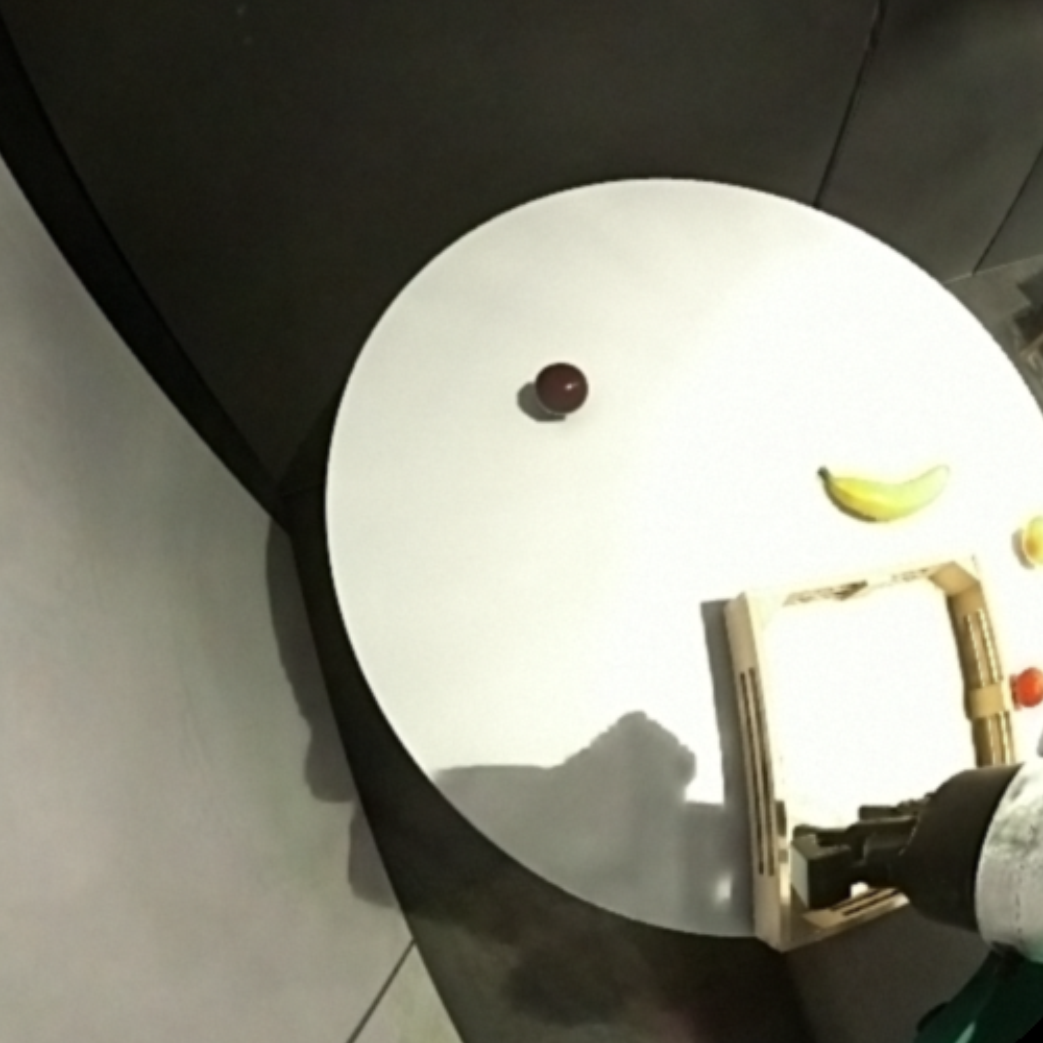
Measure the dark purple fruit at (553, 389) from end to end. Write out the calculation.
True size ~ 5.2 cm
Edge pixels: (534, 389), (588, 389)
Size in the image = 588 - 534 = 54 px
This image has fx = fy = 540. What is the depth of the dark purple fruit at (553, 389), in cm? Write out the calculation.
Distance = focal length * true size / size in the image = 540 * 5.2 / 54 = 52.0 cm
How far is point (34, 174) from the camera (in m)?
0.448
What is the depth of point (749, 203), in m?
0.746
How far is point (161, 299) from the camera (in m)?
0.769
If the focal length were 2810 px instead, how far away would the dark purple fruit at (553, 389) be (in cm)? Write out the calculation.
Distance = focal length * true size / size in the image = 2810 * 5.2 / 54 = 270.6 cm
